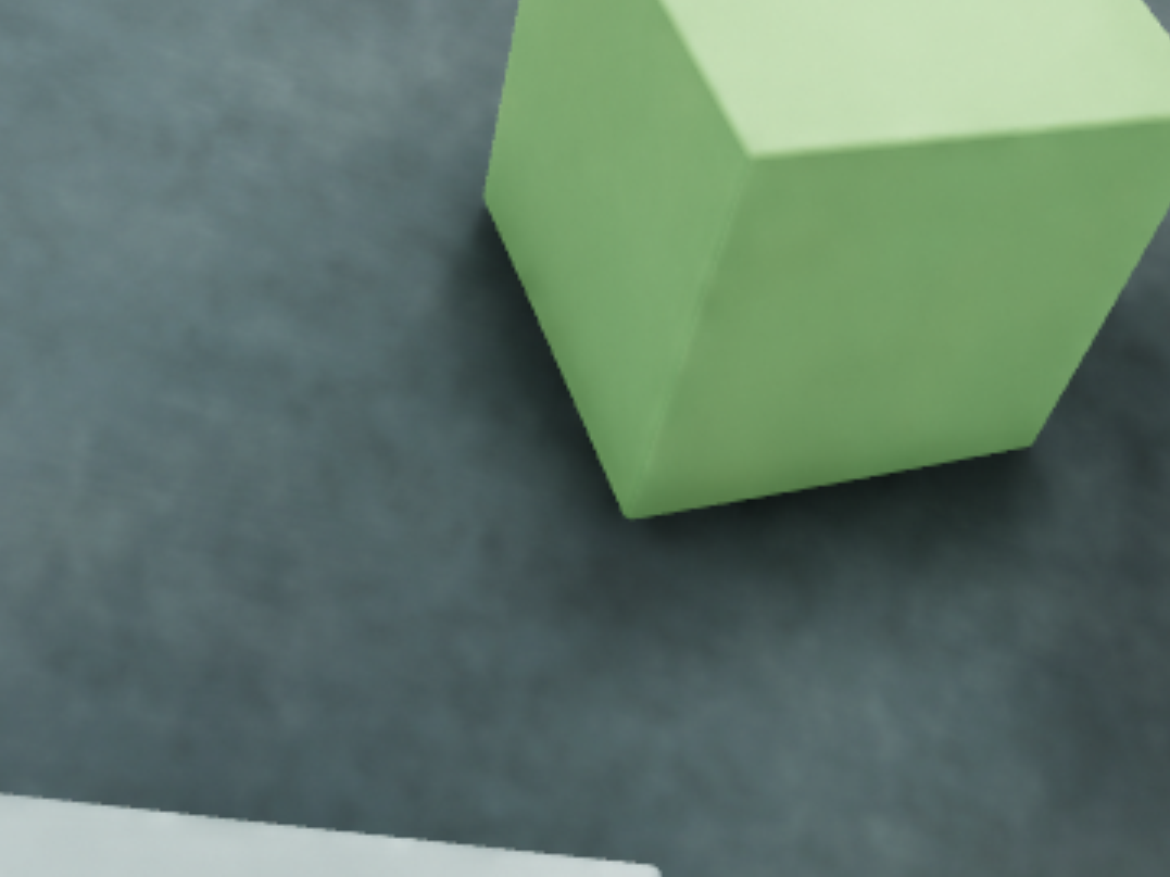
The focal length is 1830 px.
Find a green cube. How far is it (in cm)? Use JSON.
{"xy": [914, 268], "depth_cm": 24.4}
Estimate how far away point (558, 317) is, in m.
0.28
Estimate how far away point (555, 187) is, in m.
0.27
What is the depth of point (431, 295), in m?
0.29
